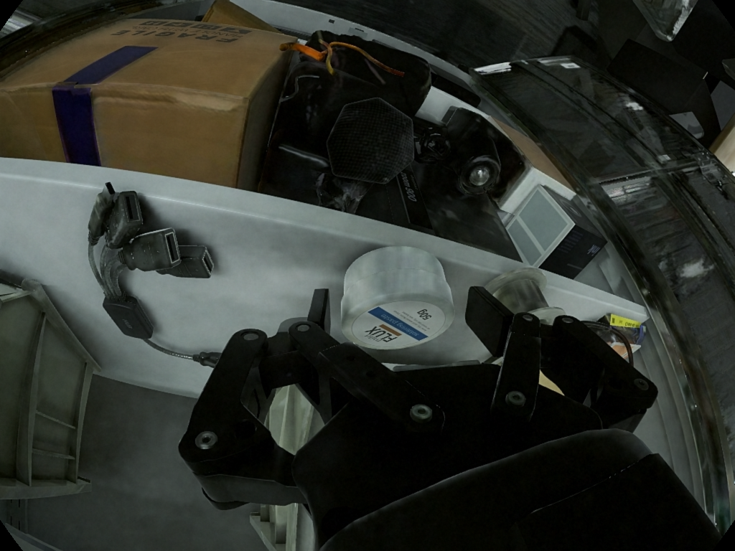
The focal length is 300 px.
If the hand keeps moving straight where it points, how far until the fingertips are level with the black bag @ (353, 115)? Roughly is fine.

Around 0.20 metres

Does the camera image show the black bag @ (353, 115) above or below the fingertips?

Above

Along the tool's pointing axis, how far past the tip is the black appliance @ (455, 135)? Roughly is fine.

Around 0.32 metres

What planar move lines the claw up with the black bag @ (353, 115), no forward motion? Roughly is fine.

0.02 metres to the left; 0.13 metres up

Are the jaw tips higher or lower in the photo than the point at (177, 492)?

Higher

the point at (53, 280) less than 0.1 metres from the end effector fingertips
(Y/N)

N

